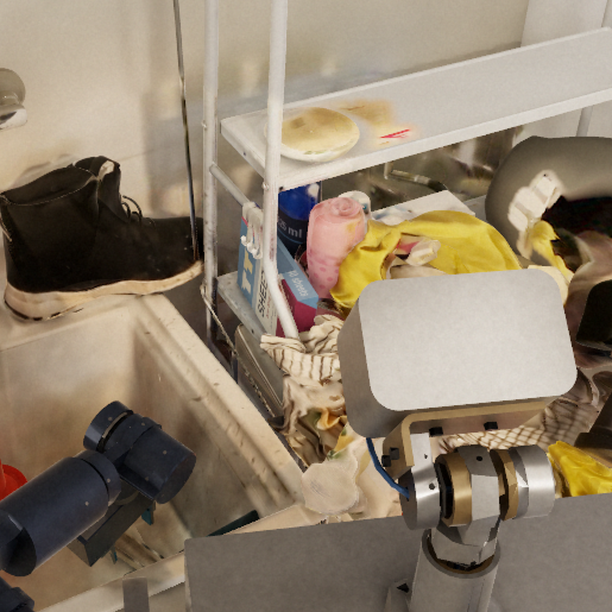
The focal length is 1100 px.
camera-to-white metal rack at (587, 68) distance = 1.50 meters
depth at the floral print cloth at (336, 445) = 1.25 meters
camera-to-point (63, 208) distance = 1.38 meters
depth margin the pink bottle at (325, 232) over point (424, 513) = 0.75 meters
